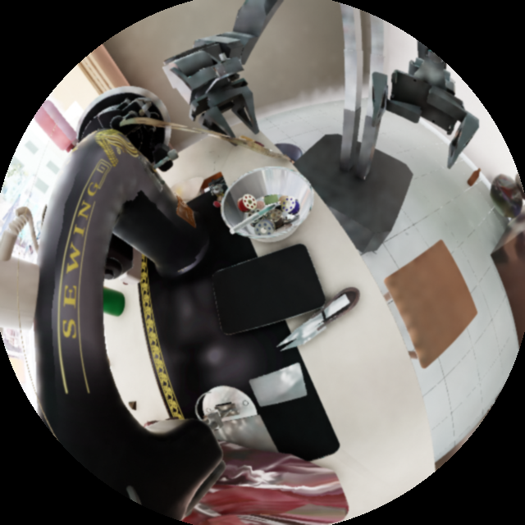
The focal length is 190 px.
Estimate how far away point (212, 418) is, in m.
0.114
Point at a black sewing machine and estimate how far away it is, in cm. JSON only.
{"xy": [169, 251], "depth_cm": 19.6}
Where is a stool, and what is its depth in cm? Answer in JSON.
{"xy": [434, 299], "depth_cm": 36.8}
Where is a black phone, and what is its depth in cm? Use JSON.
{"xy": [252, 302], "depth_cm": 18.0}
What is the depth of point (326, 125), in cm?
139.3
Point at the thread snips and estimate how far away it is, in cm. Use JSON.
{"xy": [352, 294], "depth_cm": 16.6}
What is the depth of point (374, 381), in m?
0.133
